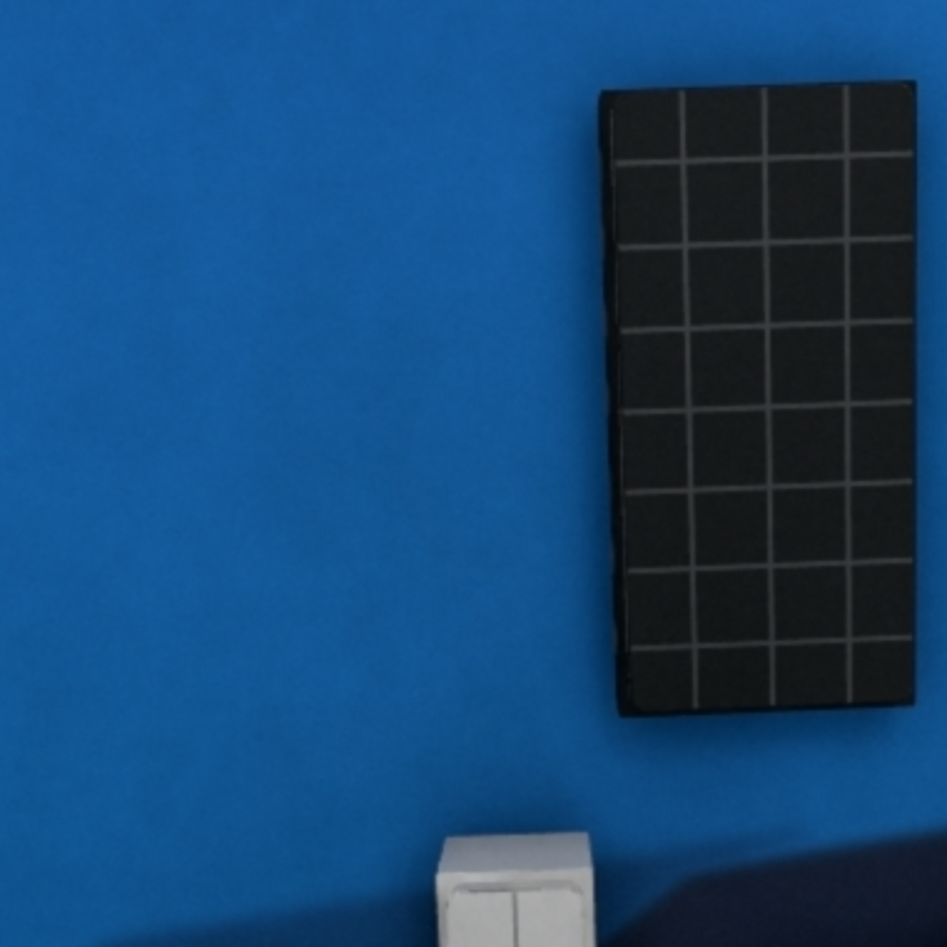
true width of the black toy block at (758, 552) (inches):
1.2
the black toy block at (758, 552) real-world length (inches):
2.5
